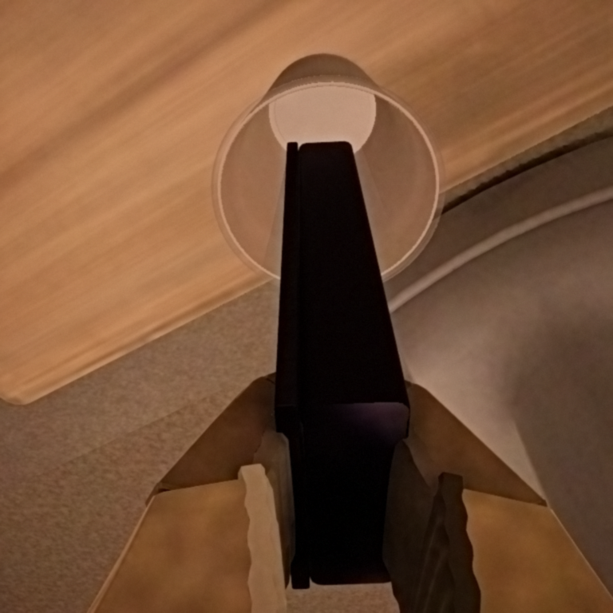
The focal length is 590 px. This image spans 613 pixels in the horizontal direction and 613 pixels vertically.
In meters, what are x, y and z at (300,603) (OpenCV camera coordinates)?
(-0.015, 0.736, 1.460)

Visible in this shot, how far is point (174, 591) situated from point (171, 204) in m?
0.33

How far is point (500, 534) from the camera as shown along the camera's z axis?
0.08 m

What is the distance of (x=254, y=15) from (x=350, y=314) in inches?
9.90

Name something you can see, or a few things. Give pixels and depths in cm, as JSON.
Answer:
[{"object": "black eraser", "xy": [350, 456], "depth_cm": 10.8}]

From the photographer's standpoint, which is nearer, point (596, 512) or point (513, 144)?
point (513, 144)

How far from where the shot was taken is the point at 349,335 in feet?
0.38

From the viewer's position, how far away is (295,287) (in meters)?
0.13

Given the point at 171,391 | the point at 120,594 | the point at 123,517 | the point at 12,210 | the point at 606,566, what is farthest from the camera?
the point at 123,517

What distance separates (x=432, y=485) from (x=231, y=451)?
0.109 feet

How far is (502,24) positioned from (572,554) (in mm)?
308

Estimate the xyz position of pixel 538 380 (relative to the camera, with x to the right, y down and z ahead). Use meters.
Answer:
(0.233, 0.074, 0.590)

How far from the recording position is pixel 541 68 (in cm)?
32.9

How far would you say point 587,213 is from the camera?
2.211 ft

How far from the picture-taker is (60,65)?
32.9 centimetres

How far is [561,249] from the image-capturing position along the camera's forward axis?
2.144 feet

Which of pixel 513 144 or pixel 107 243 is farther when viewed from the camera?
pixel 107 243

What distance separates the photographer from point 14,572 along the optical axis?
4.560ft
